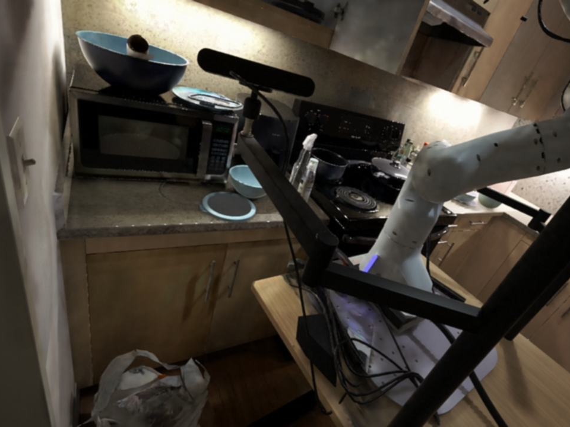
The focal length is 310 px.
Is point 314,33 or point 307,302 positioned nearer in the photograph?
point 307,302

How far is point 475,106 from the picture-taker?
2.15 meters

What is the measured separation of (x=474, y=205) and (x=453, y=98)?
2.501ft

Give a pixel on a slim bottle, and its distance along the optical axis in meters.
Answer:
(309, 183), 1.209 meters

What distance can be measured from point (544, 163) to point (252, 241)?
3.034 feet

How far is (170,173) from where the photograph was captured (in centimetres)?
114.7

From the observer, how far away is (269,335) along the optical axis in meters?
1.62

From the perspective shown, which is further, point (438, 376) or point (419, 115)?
point (419, 115)

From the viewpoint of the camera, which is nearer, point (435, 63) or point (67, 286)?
point (67, 286)

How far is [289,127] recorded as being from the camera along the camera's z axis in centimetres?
131.0

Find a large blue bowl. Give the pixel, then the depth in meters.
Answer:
[158,73], 0.948 meters

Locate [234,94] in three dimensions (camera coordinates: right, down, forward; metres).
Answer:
(-0.218, -0.540, 1.434)

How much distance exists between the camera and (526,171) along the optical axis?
0.57m

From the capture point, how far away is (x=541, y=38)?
163.1 cm

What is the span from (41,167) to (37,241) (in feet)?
0.51

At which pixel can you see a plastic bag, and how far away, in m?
(129, 398), 1.002 m

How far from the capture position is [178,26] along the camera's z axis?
3.981ft

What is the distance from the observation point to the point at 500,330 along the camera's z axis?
31.1cm

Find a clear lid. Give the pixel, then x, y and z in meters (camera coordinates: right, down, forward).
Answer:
[227,104], at (-0.209, -0.411, 1.188)

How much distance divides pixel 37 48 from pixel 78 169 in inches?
17.68

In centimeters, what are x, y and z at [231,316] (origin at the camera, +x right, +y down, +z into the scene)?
(-22.5, 45.5, 139.6)
